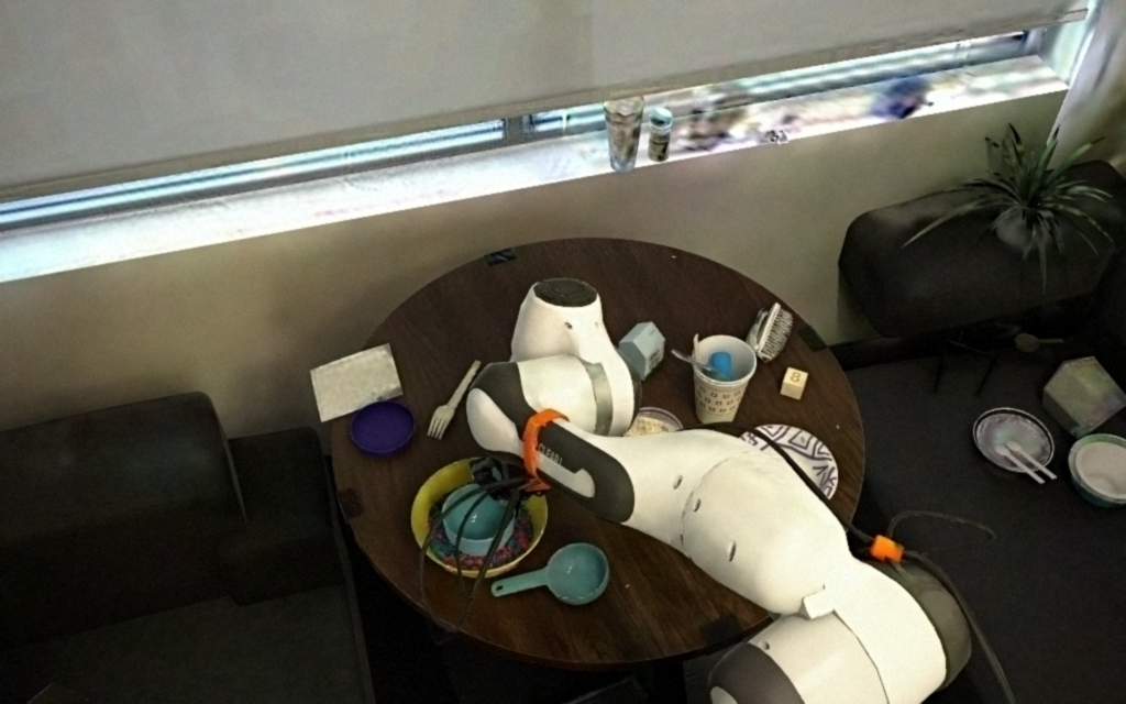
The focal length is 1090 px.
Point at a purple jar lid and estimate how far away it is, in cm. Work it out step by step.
Pixel: (389, 421)
Endpoints: (352, 439), (414, 418)
Span in pixels = √((414 - 352)² + (439 - 418)²) = 65 px
True span ≈ 9.4 cm
Distance from the camera = focal length · true span / span in pixels = 1090 · 9.4 / 65 = 157.6 cm
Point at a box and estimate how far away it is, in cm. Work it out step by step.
Pixel: (1074, 405)
Endpoints: (1057, 369), (1102, 423)
Span in pixels = √((1102 - 1057)² + (423 - 369)²) = 70 px
True span ≈ 16.0 cm
Distance from the camera = focal length · true span / span in pixels = 1090 · 16.0 / 70 = 249.1 cm
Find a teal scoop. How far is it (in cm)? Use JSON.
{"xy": [570, 572], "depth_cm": 141.3}
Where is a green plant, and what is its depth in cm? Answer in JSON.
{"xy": [1023, 216], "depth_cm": 238.0}
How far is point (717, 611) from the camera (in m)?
1.381
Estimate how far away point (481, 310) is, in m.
1.731
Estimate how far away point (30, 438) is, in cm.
197.5
